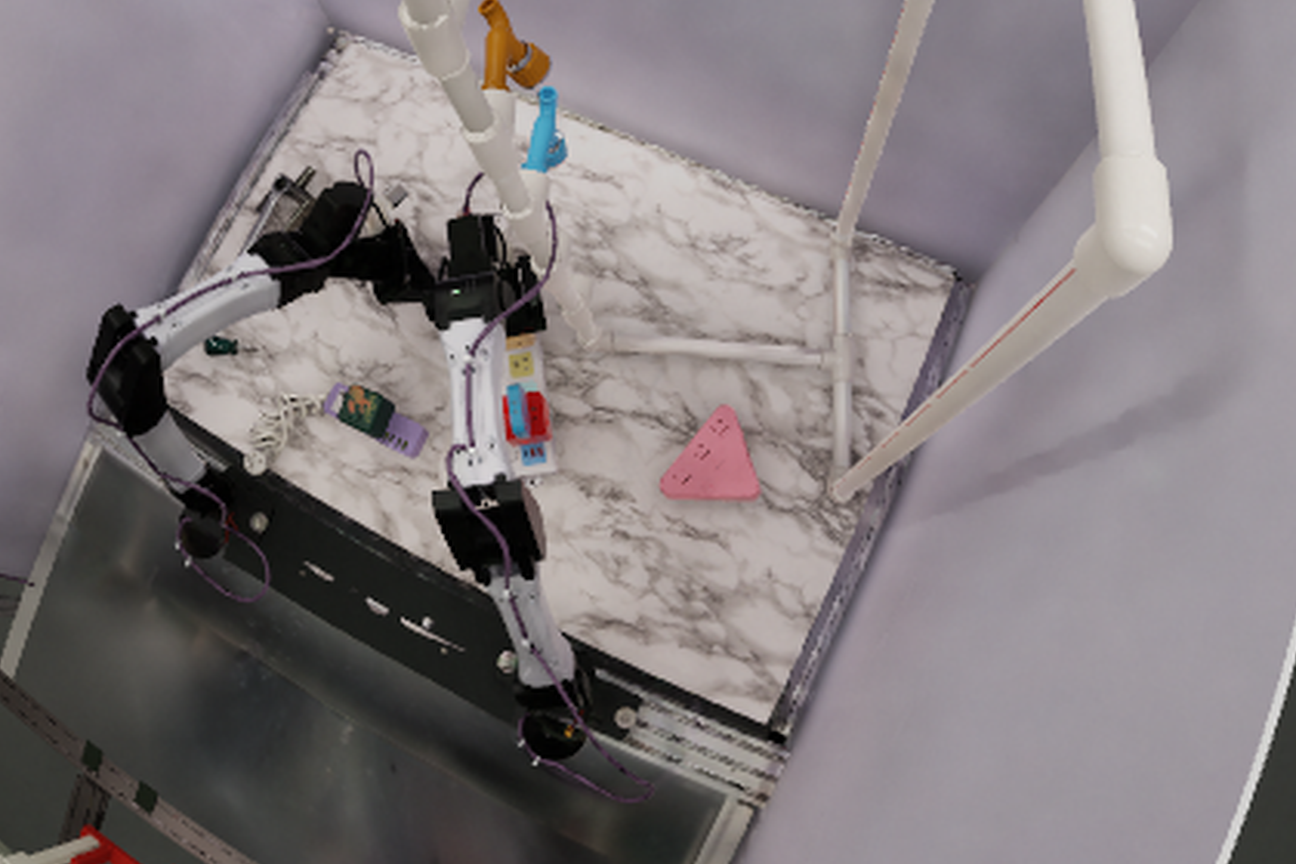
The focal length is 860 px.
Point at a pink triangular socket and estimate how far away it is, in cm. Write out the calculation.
Position in the image: (692, 476)
Edges: (710, 499), (714, 410)
Size in the image = √((714 - 710)² + (499 - 410)²) = 89 px
True size ≈ 12.3 cm
Depth = focal length × true size / size in the image = 860 × 12.3 / 89 = 118.9 cm
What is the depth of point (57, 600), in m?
1.103
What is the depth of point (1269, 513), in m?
0.310
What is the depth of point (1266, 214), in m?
0.399
